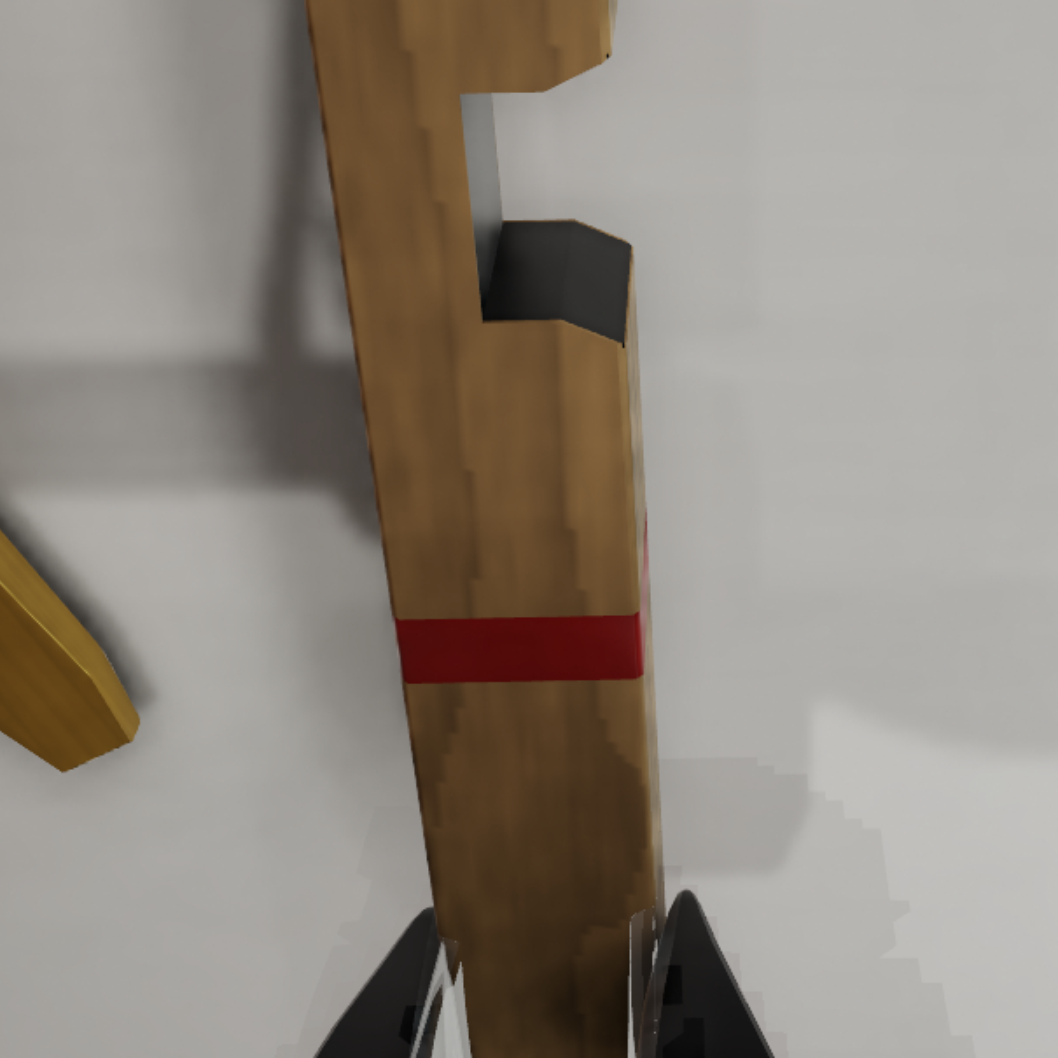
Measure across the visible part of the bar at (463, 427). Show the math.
Real span ≈ 1.3 cm
Endpoints: (365, 432), (641, 419)
Span in the image = √((641 − 365)² + (432 − 419)²) = 276 px
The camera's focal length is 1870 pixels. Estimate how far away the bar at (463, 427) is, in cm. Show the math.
Depth = focal length × real span ÷ span in the image = 1870 × 1.3 ÷ 276 = 8.8 cm
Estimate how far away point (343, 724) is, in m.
0.150
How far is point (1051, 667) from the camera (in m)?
0.148
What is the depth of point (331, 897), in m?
0.160
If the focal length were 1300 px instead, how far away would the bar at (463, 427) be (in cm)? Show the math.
Depth = focal length × real span ÷ span in the image = 1300 × 1.3 ÷ 276 = 6.1 cm
